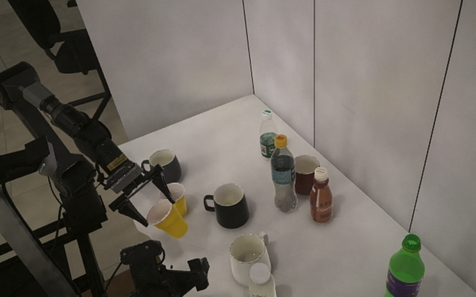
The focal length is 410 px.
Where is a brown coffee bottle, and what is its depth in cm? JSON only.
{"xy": [320, 209], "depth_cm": 104.6}
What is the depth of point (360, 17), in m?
0.896
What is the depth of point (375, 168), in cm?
105.9
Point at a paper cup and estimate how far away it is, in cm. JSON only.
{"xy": [172, 224], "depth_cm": 94.5}
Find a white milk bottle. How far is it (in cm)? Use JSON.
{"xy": [264, 281], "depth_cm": 82.6}
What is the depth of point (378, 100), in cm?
94.5
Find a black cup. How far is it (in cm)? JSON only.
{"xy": [225, 199], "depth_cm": 115.4}
